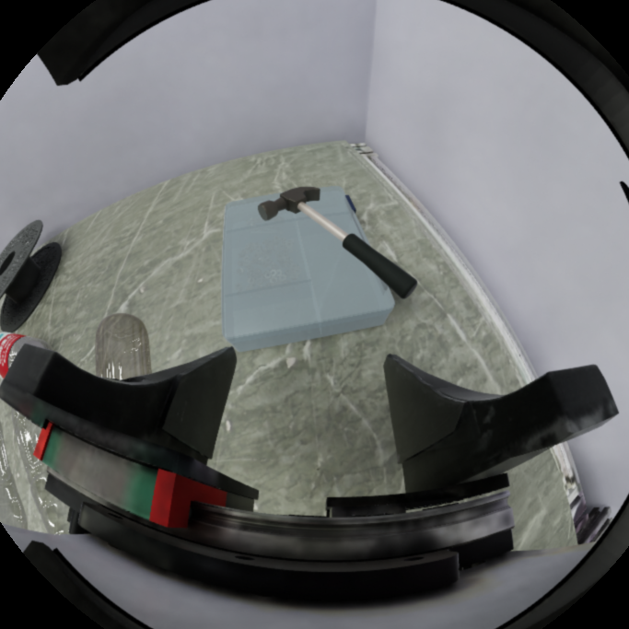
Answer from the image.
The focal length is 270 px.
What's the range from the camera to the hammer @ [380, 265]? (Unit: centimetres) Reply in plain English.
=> The hammer @ [380, 265] sits 20.5 centimetres from the camera.
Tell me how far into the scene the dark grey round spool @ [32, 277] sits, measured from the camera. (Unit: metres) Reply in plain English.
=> The camera is separated from the dark grey round spool @ [32, 277] by 0.269 metres.
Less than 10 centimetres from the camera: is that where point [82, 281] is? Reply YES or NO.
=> NO
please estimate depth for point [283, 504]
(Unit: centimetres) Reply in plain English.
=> From the viewpoint of this photo, point [283, 504] is 16.0 centimetres away.
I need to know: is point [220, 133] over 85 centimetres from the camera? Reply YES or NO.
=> NO
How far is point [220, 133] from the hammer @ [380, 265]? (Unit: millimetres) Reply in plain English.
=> Measured in 3D, the distance from point [220, 133] to the hammer @ [380, 265] is 377 millimetres.
